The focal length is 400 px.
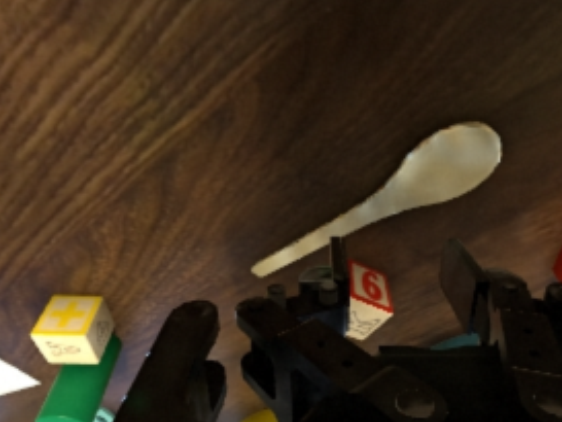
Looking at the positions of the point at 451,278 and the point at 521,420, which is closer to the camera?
the point at 521,420

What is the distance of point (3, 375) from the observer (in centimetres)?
31.7

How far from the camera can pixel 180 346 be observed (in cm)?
10.1

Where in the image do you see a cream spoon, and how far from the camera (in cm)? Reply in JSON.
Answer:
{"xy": [451, 163], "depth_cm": 18.3}

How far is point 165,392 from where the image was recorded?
0.284 ft

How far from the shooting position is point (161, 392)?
8.7 centimetres

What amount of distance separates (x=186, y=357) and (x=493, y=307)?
0.09m

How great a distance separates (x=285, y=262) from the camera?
8.92 inches

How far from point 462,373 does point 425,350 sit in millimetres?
11

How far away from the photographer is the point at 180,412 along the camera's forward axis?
81mm

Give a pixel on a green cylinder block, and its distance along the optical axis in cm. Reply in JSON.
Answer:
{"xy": [87, 394], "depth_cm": 24.7}

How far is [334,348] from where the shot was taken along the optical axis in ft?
0.30

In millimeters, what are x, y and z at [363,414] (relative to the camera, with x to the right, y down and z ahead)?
(16, 40, 75)

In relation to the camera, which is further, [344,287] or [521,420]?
[344,287]

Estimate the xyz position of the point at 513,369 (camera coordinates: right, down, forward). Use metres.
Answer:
(0.049, 0.033, 0.077)

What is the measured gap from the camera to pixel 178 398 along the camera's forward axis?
8.5 centimetres

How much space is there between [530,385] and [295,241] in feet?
0.49

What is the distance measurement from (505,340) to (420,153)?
103mm
